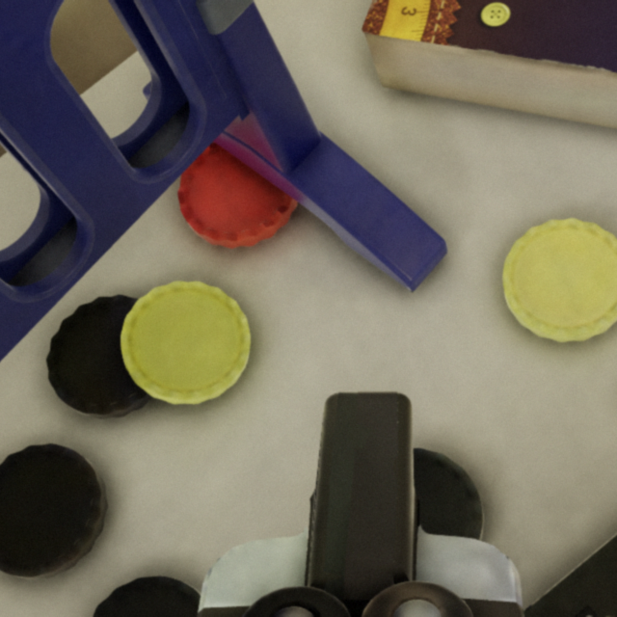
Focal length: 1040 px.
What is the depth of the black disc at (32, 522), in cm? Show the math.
Actual size ≈ 3.2 cm
Edge pixels: (2, 571), (78, 452)
Size in the image = sqrt((78 - 2)^2 + (571 - 452)^2) = 141 px
Distance from the camera = focal length * actual size / size in the image = 1040 * 3.2 / 141 = 23.6 cm
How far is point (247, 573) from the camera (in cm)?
11.8
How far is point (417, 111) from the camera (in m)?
0.288
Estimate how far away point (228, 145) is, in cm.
27.5
